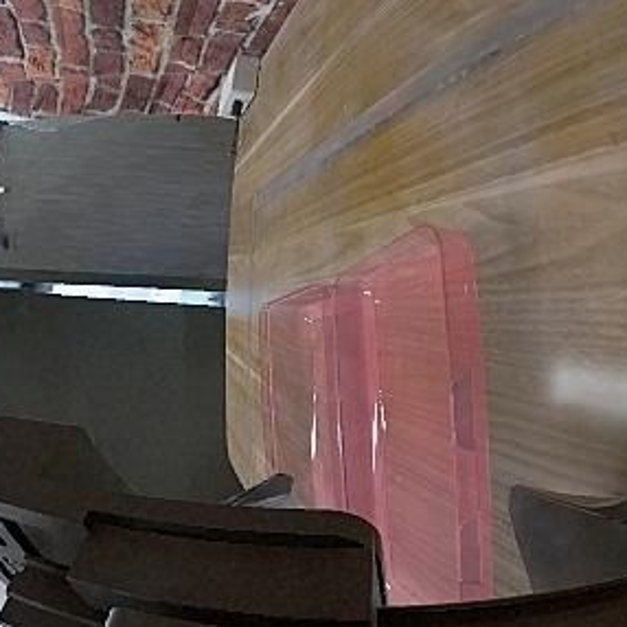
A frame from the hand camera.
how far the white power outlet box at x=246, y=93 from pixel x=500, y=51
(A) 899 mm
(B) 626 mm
B
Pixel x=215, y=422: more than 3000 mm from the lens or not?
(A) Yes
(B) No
B
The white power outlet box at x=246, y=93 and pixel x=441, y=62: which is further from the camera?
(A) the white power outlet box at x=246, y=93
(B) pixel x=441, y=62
A
